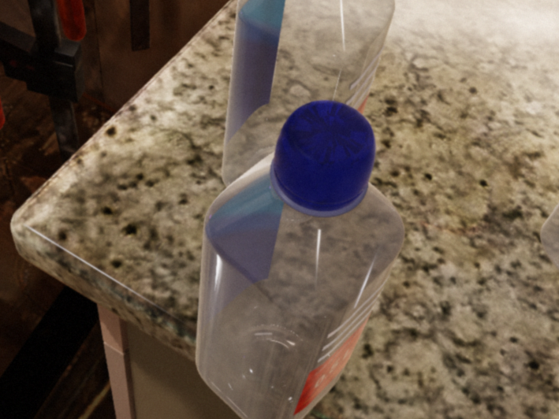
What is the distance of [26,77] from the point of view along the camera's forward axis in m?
0.61

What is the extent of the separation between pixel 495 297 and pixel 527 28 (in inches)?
8.78

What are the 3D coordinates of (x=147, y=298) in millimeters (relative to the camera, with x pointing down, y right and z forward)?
(46, -67, 394)

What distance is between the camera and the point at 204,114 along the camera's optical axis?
0.47 m

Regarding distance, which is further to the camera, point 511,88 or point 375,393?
point 511,88

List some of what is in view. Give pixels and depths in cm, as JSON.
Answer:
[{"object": "empty water bottle", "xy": [301, 328], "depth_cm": 26.2}]

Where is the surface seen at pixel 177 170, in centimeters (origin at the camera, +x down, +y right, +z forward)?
(-2.2, -5.8, 44.0)

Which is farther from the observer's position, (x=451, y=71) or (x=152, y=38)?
(x=152, y=38)

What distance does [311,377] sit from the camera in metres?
0.30

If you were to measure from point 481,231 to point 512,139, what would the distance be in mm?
77

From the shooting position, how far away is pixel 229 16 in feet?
1.70

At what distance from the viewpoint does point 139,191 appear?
429 millimetres

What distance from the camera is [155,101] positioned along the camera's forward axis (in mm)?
468

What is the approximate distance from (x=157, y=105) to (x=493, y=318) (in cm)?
22.9

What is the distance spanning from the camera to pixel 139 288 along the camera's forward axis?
39.6 cm

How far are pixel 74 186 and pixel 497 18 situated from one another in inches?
12.51

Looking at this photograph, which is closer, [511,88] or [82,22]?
[511,88]

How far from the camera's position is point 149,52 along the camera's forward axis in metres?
1.24
